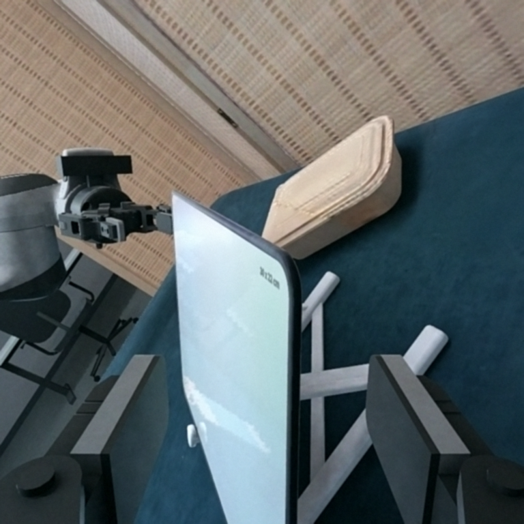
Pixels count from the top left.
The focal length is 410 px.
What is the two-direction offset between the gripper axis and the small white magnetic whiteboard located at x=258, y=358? The sideways and vertical offset from the gripper's axis to the small white magnetic whiteboard located at x=258, y=358 is 0.3 cm to the left and 3.2 cm down.
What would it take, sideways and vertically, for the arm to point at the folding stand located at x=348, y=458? Adjust 5.5 cm to the right and 13.3 cm down.
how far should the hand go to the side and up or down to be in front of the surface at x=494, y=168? 18.4 cm to the right and 4.5 cm up should do it.
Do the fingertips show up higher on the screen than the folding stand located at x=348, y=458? Yes.
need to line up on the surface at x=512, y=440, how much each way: 12.7 cm to the right and 8.4 cm down should do it.
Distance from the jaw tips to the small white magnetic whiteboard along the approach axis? The small white magnetic whiteboard is 7.7 cm ahead.
